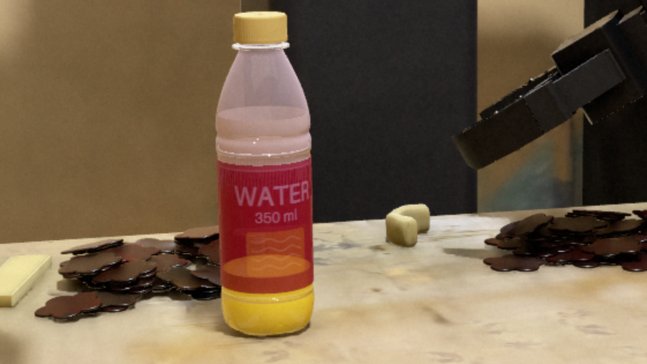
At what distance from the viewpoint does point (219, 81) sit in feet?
5.62

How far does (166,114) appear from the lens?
1701 millimetres

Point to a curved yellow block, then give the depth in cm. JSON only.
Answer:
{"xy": [407, 227], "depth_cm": 109.0}

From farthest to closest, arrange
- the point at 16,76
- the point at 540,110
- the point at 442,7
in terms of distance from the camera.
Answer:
1. the point at 16,76
2. the point at 442,7
3. the point at 540,110

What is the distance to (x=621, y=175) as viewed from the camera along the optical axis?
1.77 meters

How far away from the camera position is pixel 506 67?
5.931 ft

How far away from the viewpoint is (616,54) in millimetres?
1019

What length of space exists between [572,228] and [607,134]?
74.1 cm

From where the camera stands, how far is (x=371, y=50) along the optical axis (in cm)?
126.1

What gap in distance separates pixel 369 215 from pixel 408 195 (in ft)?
0.12

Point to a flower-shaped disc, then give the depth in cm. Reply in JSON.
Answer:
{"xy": [181, 282], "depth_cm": 98.4}

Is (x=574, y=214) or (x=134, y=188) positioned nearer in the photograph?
(x=574, y=214)

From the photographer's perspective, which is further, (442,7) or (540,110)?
(442,7)

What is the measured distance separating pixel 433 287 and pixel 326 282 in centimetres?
6.9

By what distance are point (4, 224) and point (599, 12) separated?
27.75 inches

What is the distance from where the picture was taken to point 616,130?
1774 mm

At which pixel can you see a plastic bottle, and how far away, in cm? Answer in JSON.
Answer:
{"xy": [270, 195], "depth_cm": 88.1}

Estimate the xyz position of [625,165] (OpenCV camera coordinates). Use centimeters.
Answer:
(33.8, -1.8, 176.0)

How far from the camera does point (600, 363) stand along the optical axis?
2.783 feet

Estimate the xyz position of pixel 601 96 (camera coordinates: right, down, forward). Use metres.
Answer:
(0.182, -0.056, 1.029)
